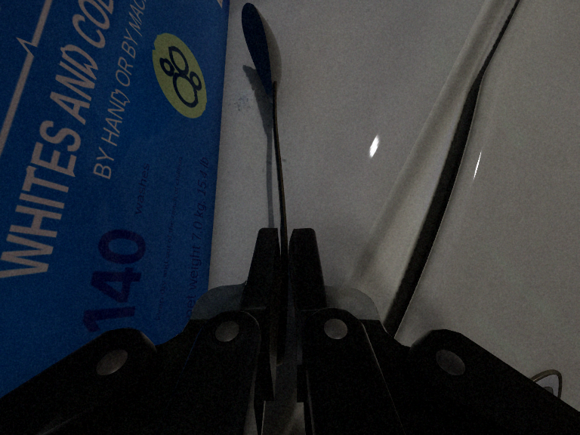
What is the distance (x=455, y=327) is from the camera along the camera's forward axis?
11.4 cm

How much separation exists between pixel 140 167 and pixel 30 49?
46 millimetres

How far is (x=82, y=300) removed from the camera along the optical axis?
84mm

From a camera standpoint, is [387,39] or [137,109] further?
[387,39]

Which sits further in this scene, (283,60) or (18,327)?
(283,60)

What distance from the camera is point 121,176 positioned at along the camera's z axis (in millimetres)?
99

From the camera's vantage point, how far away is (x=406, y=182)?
0.127 meters

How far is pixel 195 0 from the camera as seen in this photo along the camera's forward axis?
154mm

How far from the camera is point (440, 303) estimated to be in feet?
0.372

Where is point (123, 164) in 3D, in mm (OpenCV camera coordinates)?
(-67, -22, 100)

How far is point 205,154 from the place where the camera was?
147 mm

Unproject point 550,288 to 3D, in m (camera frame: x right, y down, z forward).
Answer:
(0.125, 0.034, 0.119)

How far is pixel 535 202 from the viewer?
11.7 cm

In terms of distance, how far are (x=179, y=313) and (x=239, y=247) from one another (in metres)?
0.043

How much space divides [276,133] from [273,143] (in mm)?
43

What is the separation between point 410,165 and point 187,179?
0.116 m

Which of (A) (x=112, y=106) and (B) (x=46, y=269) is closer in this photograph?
(B) (x=46, y=269)
